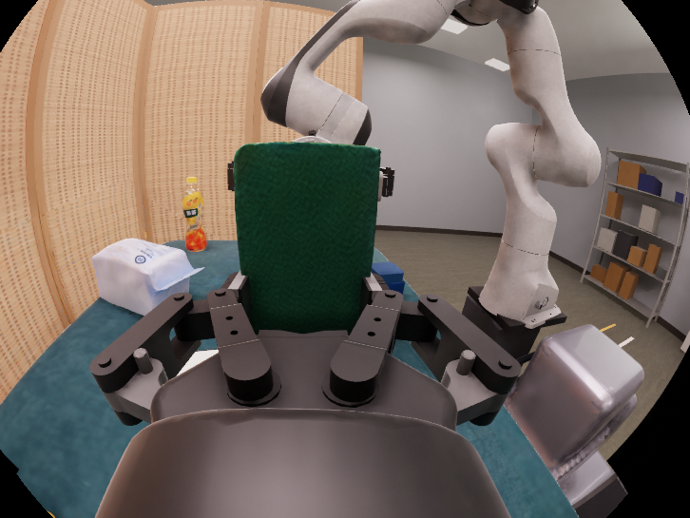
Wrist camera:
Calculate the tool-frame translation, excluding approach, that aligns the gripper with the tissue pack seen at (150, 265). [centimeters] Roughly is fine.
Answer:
left: 27 cm and down: 7 cm
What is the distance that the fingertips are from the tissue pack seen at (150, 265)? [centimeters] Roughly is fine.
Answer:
roughly 36 cm
